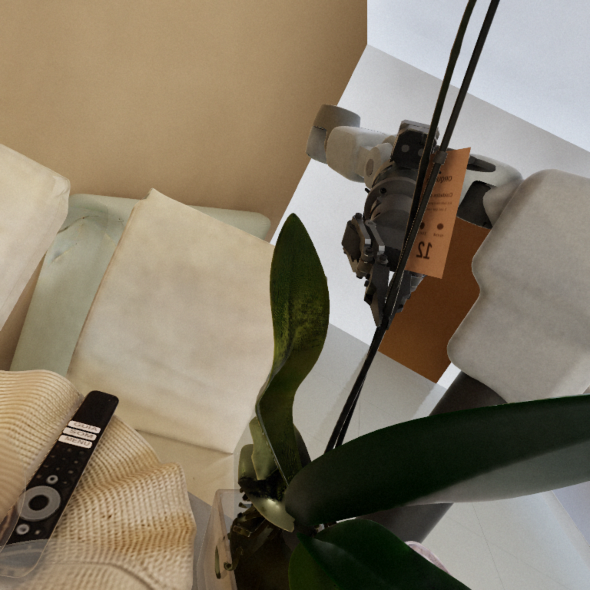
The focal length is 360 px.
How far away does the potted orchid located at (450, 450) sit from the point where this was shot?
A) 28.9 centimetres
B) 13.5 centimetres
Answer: B) 13.5 centimetres
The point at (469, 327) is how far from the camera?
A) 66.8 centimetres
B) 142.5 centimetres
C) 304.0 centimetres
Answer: A) 66.8 centimetres
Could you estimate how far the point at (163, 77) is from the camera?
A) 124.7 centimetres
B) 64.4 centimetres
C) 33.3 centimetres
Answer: A) 124.7 centimetres
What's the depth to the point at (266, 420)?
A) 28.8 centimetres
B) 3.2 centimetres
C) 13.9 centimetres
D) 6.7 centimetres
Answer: A) 28.8 centimetres
